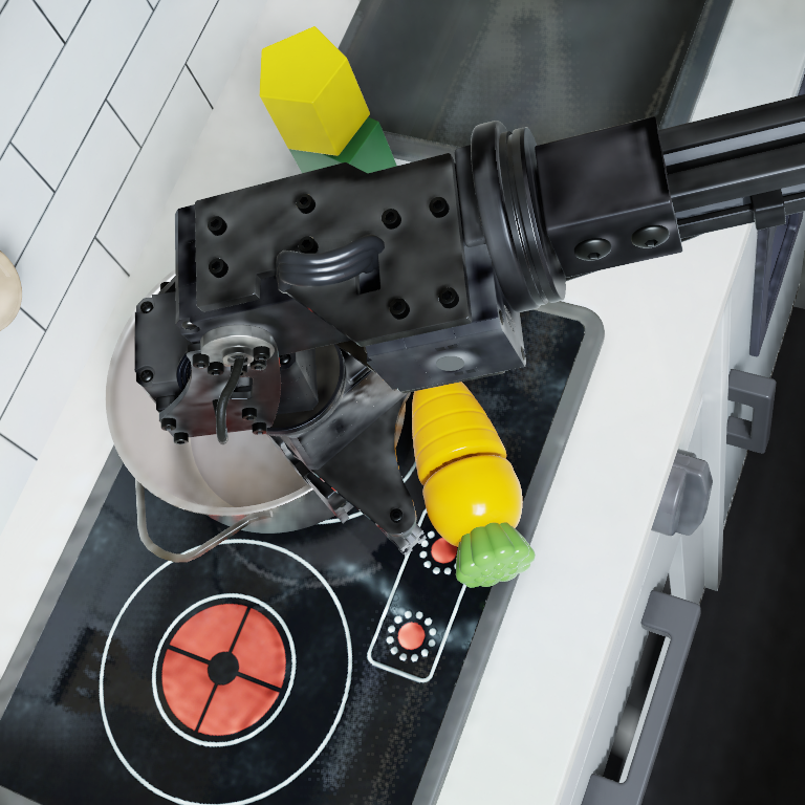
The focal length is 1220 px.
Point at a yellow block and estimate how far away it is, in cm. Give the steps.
Position in the image: (316, 80)
Opposite edges: (286, 37), (337, 155)
Apparent size = sqrt((337 - 286)**2 + (155 - 37)**2) = 129 px
True size ~ 5.4 cm
Depth = focal length * true size / apparent size = 1220 * 5.4 / 129 = 51.1 cm
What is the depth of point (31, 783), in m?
0.496
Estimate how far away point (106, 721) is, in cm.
49.9
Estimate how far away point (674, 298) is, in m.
0.519
